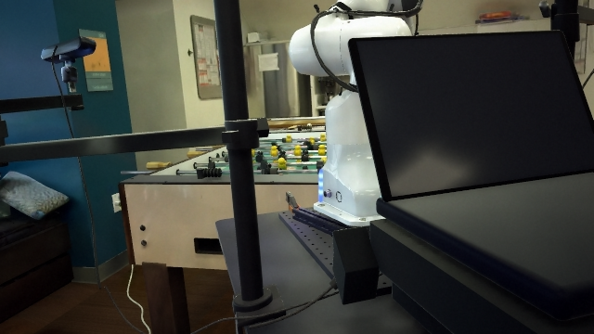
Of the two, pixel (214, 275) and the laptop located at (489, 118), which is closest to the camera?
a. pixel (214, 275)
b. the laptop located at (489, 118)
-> b
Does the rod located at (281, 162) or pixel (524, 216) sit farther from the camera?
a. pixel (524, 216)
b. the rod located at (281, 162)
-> b
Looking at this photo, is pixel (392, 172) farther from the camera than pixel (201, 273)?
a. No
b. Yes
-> a
